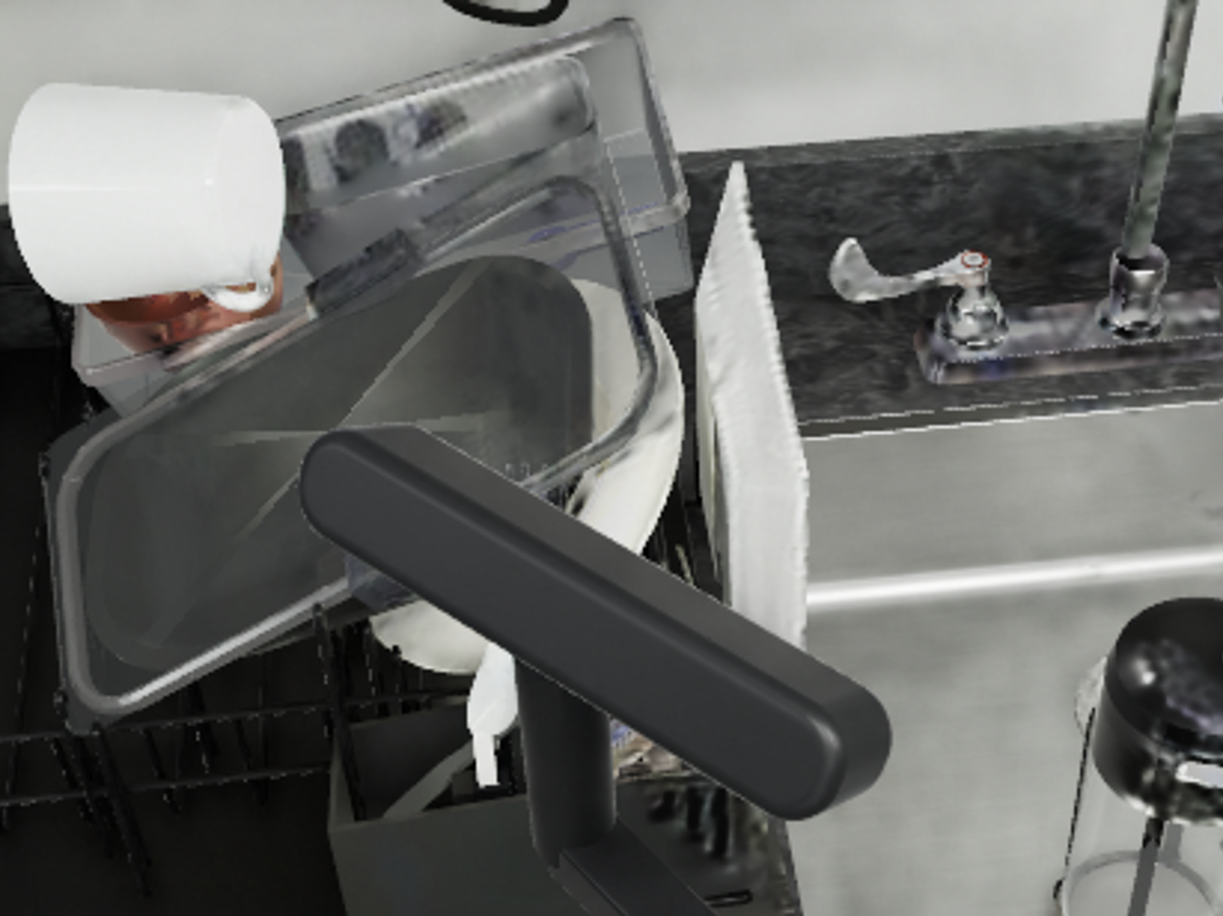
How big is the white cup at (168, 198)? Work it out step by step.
True span ≈ 13.8 cm
Opposite edges: (9, 190), (285, 204)
Span in the image = sqrt((285 - 9)^2 + (204 - 190)^2) = 276 px
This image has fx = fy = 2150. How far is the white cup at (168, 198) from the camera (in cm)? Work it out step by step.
Distance from the camera = focal length * true span / span in the image = 2150 * 13.8 / 276 = 107.5 cm
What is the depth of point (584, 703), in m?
0.552
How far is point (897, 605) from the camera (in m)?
1.375
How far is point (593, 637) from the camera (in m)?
0.533
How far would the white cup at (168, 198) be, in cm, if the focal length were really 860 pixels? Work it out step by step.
Distance from the camera = focal length * true span / span in the image = 860 * 13.8 / 276 = 43.0 cm
